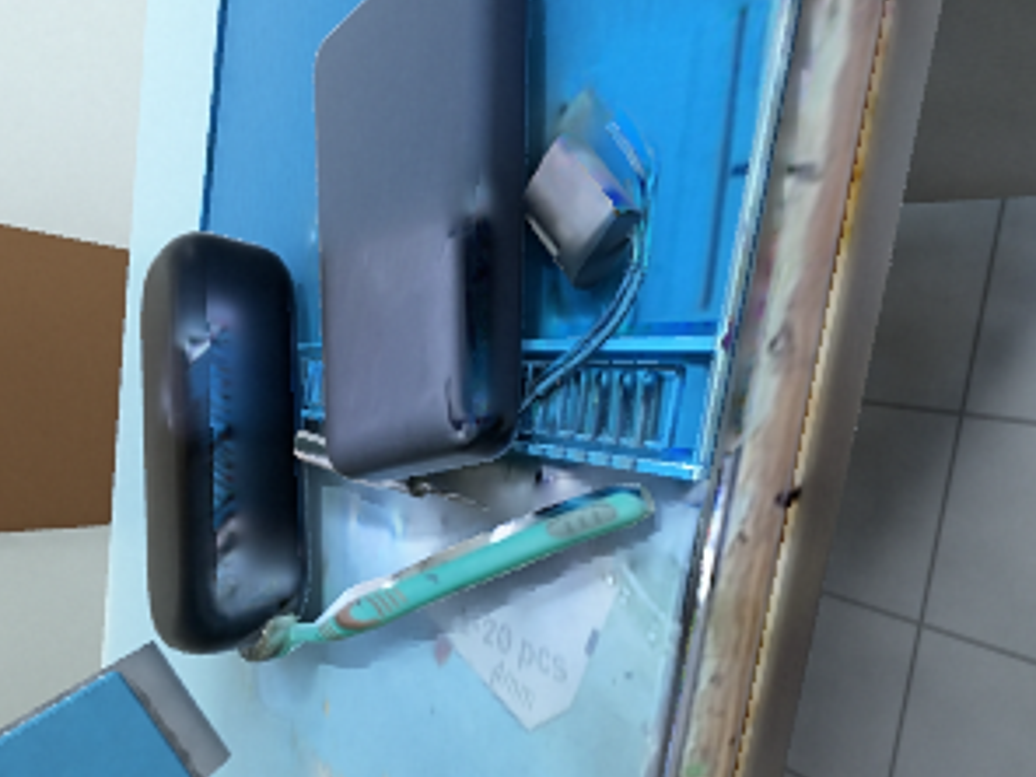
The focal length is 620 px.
Q: Is the breadth of the black rounded case at <218, 456> smaller than 4 cm?
A: no
Q: Please, the length of the black rounded case at <218, 456>? Roughly is fine.
A: I make the black rounded case at <218, 456> about 14 cm.
Q: Tell me how far into the scene the black rounded case at <218, 456> sits, measured from the camera. Roughly is fine.
A: That's 20 cm.
